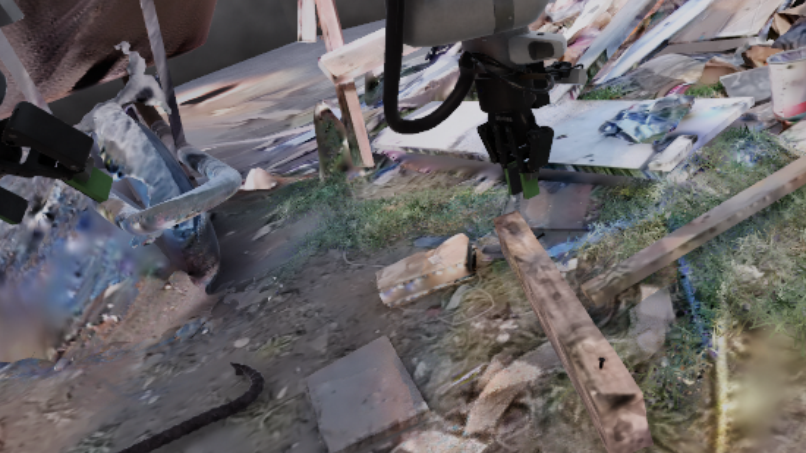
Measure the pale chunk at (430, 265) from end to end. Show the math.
Physical size ≈ 14.2 cm
Opposite edges: (377, 284), (473, 251)
Size in the image = √((473 − 377)² + (284 − 251)²) = 102 px
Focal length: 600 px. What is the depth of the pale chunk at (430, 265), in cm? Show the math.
Distance = focal length × physical size ÷ size in the image = 600 × 14.2 ÷ 102 = 83.5 cm
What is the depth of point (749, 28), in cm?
110.4
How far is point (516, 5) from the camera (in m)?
0.634
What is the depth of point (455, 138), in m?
1.217
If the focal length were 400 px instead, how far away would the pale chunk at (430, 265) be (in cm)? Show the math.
Distance = focal length × physical size ÷ size in the image = 400 × 14.2 ÷ 102 = 55.7 cm
